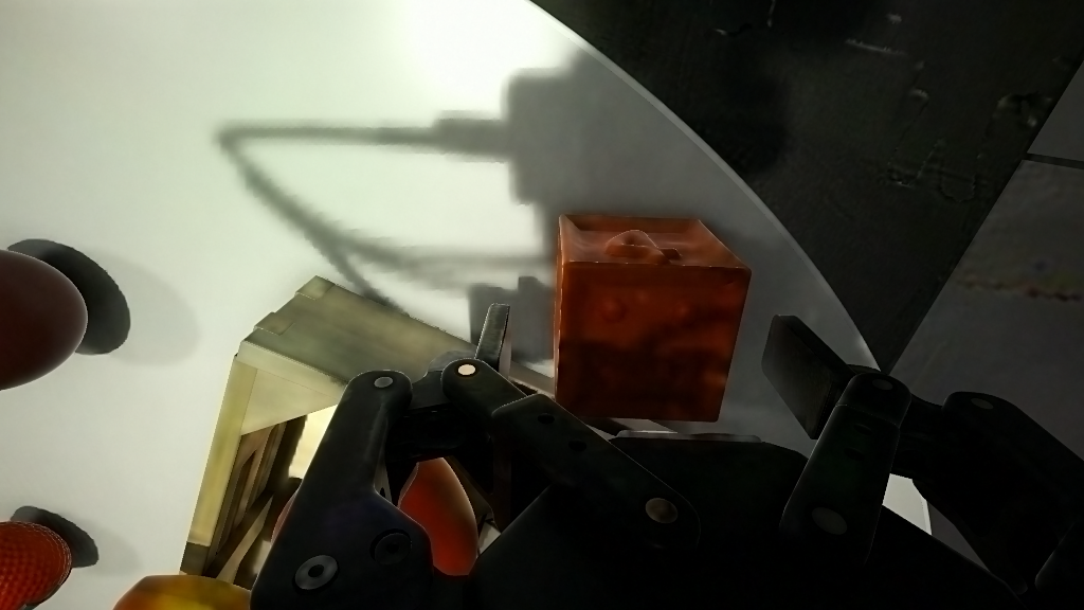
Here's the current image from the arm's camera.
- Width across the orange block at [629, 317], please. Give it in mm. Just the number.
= 54
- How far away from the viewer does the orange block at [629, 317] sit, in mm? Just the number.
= 144
